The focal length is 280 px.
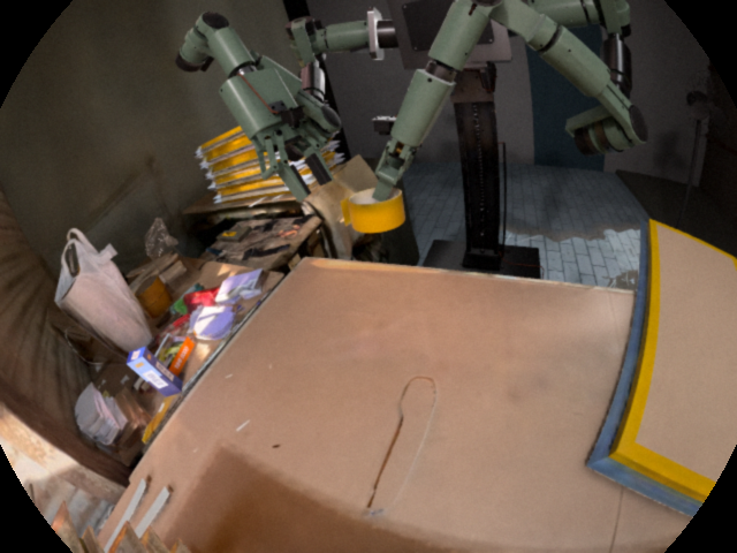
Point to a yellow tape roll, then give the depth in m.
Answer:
[389,216], 0.376 m

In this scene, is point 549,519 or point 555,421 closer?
point 549,519

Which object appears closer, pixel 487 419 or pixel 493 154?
pixel 487 419

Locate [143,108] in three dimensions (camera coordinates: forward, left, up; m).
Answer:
(0.933, 1.183, 0.880)

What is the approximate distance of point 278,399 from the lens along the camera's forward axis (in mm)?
313

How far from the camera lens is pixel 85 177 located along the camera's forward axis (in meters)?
0.782

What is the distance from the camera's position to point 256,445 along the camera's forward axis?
26.5 cm

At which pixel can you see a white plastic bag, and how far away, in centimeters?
(103, 296), 40.7 centimeters

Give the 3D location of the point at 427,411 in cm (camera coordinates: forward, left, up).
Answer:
(26.2, -6.2, -14.1)

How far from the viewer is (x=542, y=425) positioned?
211mm

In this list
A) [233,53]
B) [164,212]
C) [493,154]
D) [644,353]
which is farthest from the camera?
[164,212]

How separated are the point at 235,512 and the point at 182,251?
5.361 feet

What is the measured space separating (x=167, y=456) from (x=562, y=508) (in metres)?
0.463

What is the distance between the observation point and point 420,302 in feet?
1.277

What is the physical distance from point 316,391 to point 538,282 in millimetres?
341

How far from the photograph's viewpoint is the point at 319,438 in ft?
0.862

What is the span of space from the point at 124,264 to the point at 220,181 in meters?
0.780

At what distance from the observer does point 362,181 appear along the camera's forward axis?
43.92 inches

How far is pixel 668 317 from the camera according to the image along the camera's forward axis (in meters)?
0.206
